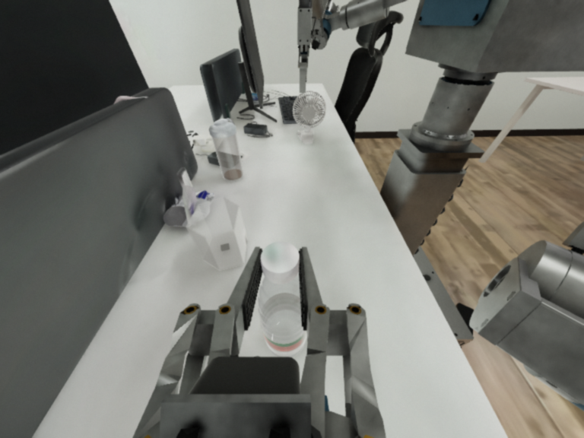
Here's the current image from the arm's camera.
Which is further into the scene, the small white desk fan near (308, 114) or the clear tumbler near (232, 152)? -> The small white desk fan sits farther back.
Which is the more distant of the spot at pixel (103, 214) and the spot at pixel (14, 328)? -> The more distant is the spot at pixel (103, 214).
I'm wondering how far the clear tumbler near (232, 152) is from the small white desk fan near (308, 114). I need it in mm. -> roughly 386mm
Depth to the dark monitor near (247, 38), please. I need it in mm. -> 739mm from the camera.
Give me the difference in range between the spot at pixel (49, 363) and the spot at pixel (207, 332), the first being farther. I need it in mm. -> By about 166mm.
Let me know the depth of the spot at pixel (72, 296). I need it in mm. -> About 305mm from the camera.
